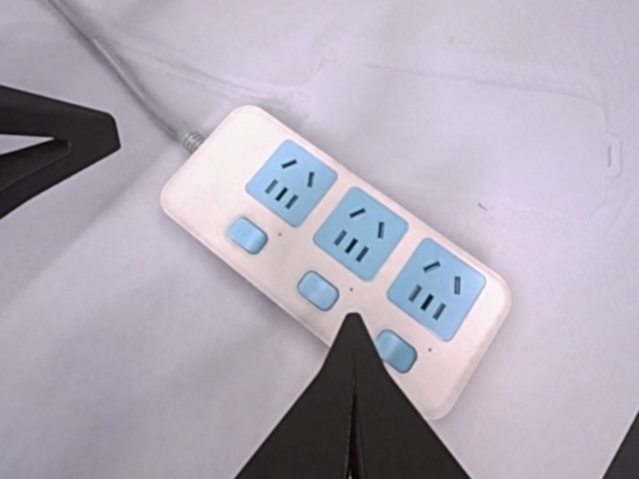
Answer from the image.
- the spot at x=57, y=171 vs the spot at x=446, y=465 closest: The spot at x=446, y=465.
- the white power strip at pixel x=426, y=334 camera distance: 5 inches.
- lens-to-spot at x=355, y=379 distance: 3 inches.
